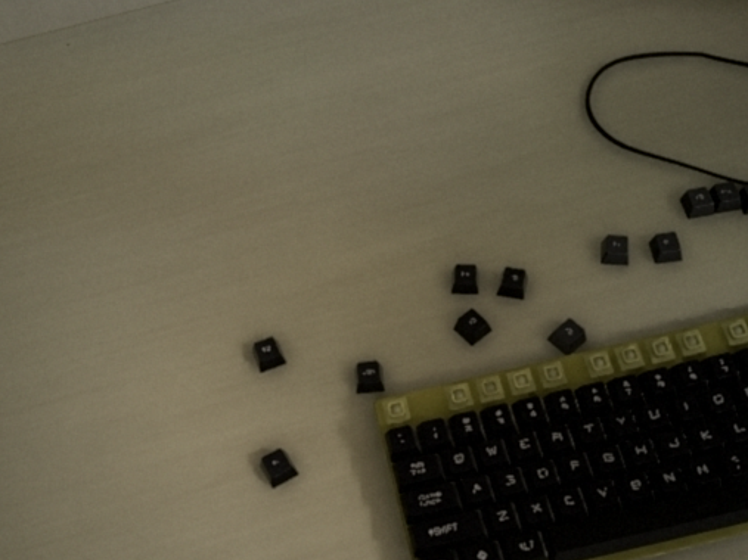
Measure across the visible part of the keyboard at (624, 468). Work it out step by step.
Actual size: about 12.4 cm
Opposite edges: (597, 349), (646, 558)
Apparent size = sqrt((646 - 597)^2 + (558 - 349)^2) = 215 px
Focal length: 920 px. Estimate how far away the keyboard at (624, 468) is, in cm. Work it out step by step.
Distance = focal length * actual size / apparent size = 920 * 12.4 / 215 = 53.1 cm
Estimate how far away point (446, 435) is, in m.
0.52
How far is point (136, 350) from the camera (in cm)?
59.5
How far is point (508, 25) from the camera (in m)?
0.70
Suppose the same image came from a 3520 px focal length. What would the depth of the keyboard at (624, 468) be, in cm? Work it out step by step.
Distance = focal length * actual size / apparent size = 3520 * 12.4 / 215 = 203.0 cm
